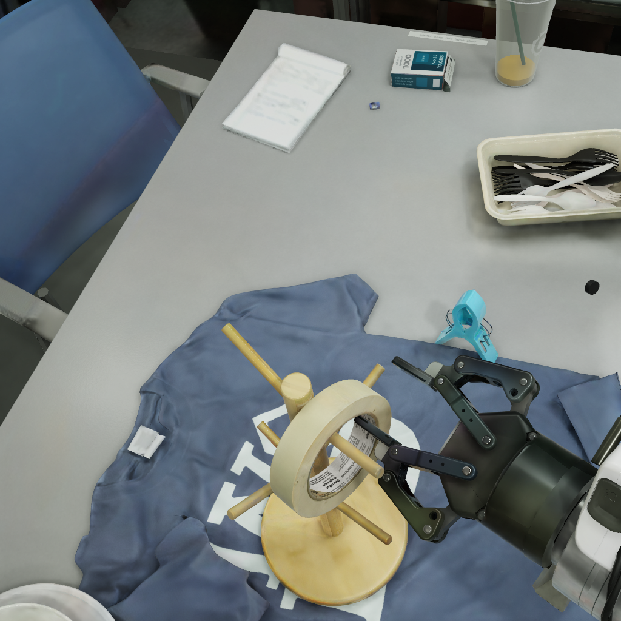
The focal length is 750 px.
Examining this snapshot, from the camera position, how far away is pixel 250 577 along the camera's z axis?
82.0 cm

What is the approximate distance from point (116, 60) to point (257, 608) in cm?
99.5

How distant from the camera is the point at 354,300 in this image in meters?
1.00

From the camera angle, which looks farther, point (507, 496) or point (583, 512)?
point (507, 496)

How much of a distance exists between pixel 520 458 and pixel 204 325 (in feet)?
1.94

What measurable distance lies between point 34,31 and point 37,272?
0.41m

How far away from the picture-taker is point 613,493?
422mm

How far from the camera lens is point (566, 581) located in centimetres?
45.7

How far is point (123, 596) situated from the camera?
2.686ft

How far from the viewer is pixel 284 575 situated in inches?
31.71

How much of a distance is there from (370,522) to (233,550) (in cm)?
22.2

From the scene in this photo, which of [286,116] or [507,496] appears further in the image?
[286,116]

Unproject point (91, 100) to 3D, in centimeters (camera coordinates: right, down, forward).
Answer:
(-39.4, -37.7, 134.5)

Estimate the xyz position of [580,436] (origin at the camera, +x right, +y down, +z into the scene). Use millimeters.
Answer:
(310, 145, 861)

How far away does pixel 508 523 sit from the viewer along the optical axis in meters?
0.48

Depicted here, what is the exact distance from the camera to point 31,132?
50.70 inches
